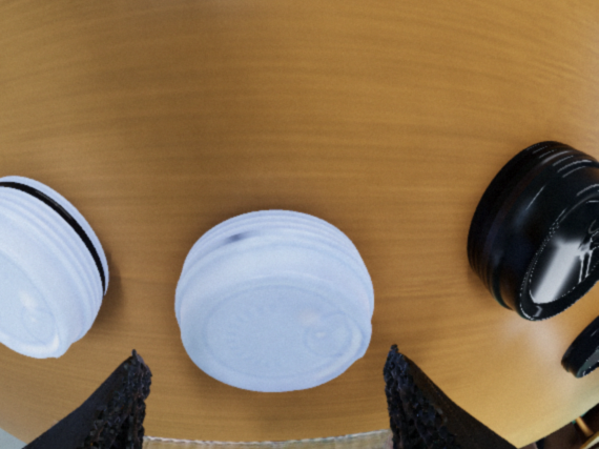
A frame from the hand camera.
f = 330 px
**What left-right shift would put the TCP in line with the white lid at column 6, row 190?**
106 millimetres to the left to line up with the white lid at column 6, row 190.

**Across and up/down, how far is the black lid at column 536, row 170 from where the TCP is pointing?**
I'd say 104 millimetres to the right and 70 millimetres up.

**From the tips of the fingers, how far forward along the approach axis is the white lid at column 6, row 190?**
Approx. 30 millimetres.

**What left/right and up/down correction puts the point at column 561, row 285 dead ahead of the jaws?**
I'd say 134 millimetres to the right and 24 millimetres up.

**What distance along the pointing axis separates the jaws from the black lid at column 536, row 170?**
Something like 24 millimetres.

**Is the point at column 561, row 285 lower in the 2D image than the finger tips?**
No.

